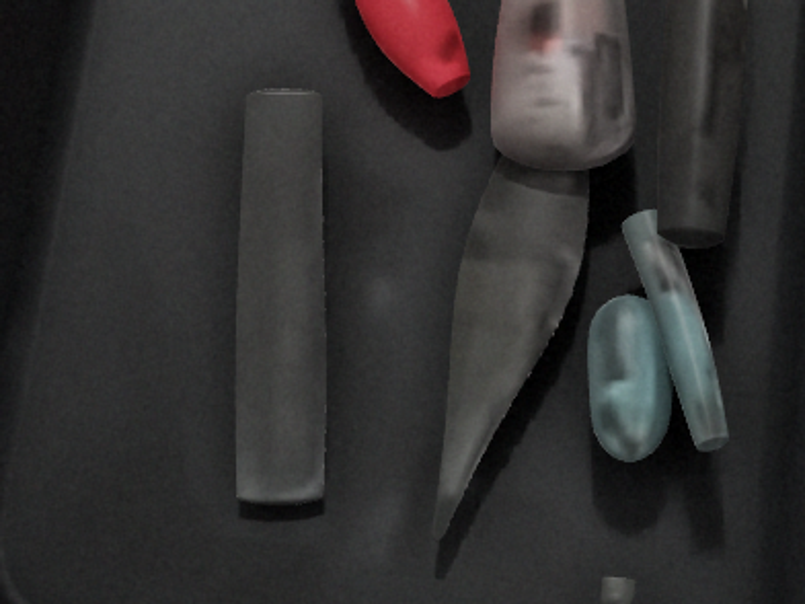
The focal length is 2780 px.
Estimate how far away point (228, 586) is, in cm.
47.5
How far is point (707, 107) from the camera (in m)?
0.475
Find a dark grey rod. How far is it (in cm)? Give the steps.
Location: (688, 124)
Endpoints: (659, 120), (739, 125)
Size in the image = √((739 - 659)² + (125 - 120)²) = 80 px
Real size ≈ 1.4 cm
Depth = focal length × real size / size in the image = 2780 × 1.4 / 80 = 48.6 cm
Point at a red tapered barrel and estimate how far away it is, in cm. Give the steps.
Location: (422, 54)
Endpoints: (386, 54), (457, 24)
Size in the image = √((457 - 386)² + (54 - 24)²) = 77 px
Real size ≈ 1.4 cm
Depth = focal length × real size / size in the image = 2780 × 1.4 / 77 = 50.5 cm
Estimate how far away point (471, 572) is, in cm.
47.6
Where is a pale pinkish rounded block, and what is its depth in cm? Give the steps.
Location: (567, 66)
Endpoints: (492, 85), (634, 85)
Size in the image = 634 - 492 = 142 px
Real size ≈ 2.5 cm
Depth = focal length × real size / size in the image = 2780 × 2.5 / 142 = 48.9 cm
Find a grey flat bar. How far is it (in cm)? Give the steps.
Location: (280, 157)
Endpoints: (281, 88), (281, 504)
Size in the image = 504 - 88 = 416 px
Real size ≈ 7.3 cm
Depth = focal length × real size / size in the image = 2780 × 7.3 / 416 = 48.8 cm
